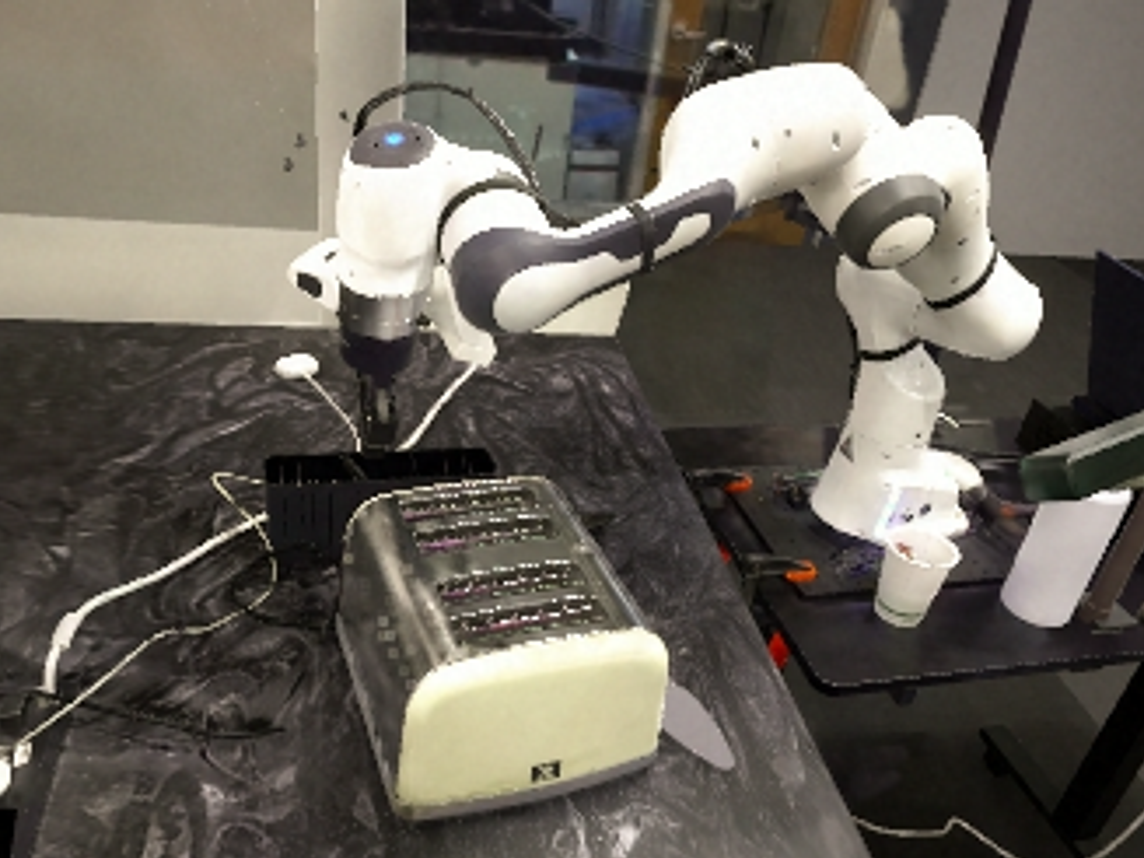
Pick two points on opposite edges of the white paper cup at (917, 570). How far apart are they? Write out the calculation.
Real span ≈ 12.8 cm
Edges: (908, 626), (924, 529)
Span in the image = √((924 − 908)² + (626 − 529)²) = 98 px
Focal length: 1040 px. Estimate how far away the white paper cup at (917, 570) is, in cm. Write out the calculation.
Distance = focal length × real span ÷ span in the image = 1040 × 12.8 ÷ 98 = 135.8 cm
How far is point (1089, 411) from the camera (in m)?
1.71
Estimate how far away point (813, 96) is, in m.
0.92
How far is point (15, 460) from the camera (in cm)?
129.4
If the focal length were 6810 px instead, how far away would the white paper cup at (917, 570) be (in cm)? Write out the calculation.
Distance = focal length × real span ÷ span in the image = 6810 × 12.8 ÷ 98 = 889.5 cm
